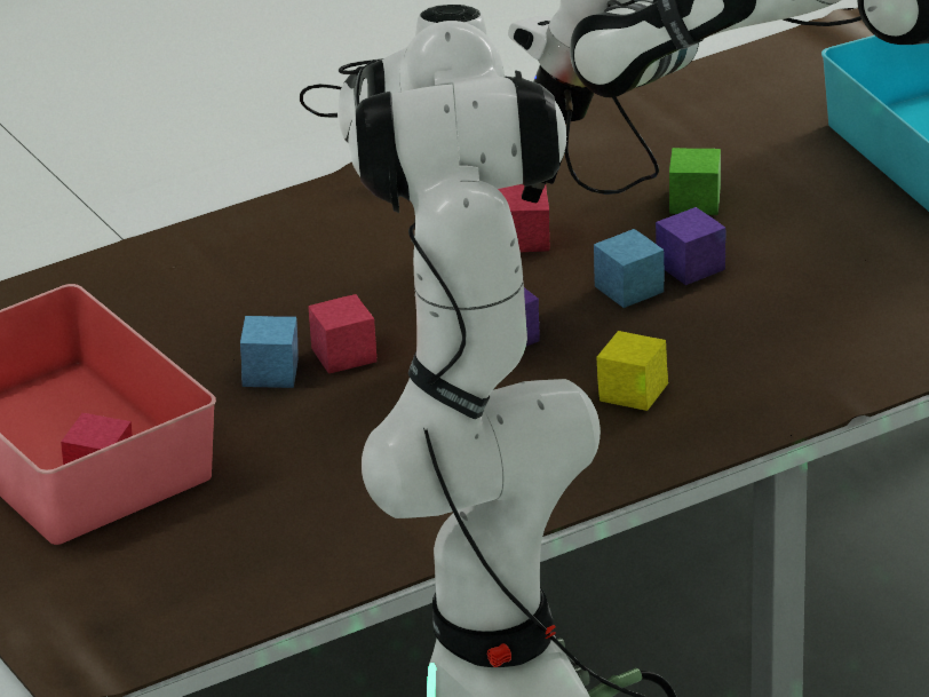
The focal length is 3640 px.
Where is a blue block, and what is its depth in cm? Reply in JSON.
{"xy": [274, 351], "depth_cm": 430.3}
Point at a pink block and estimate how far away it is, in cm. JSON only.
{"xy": [339, 333], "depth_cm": 432.7}
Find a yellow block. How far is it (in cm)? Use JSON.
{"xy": [634, 377], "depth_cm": 423.0}
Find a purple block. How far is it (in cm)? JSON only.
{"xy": [681, 235], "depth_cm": 446.5}
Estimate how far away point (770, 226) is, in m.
4.591
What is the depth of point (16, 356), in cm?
433.6
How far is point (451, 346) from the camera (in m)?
3.660
